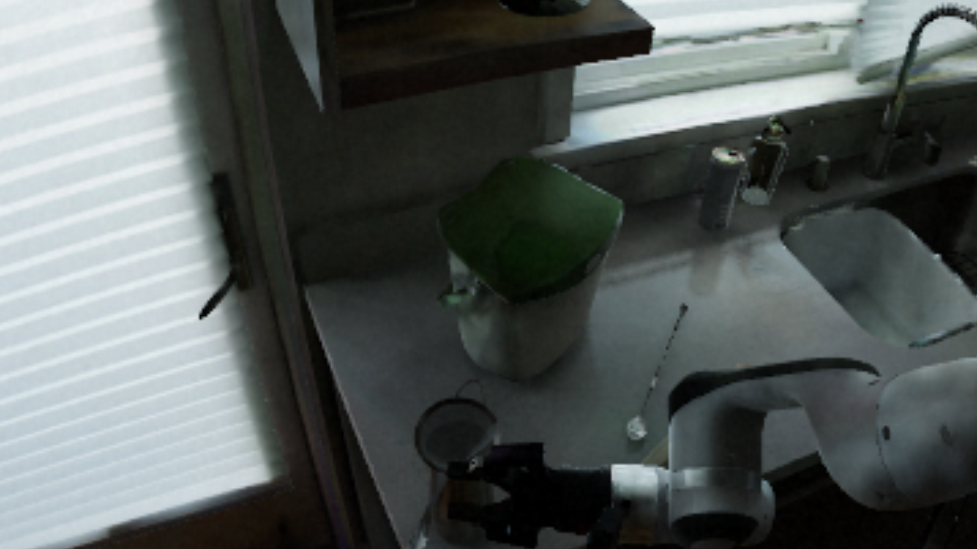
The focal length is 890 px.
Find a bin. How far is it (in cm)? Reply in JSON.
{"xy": [514, 320], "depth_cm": 119.6}
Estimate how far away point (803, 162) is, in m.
1.806
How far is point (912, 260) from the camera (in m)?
1.735
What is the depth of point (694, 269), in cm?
154.0
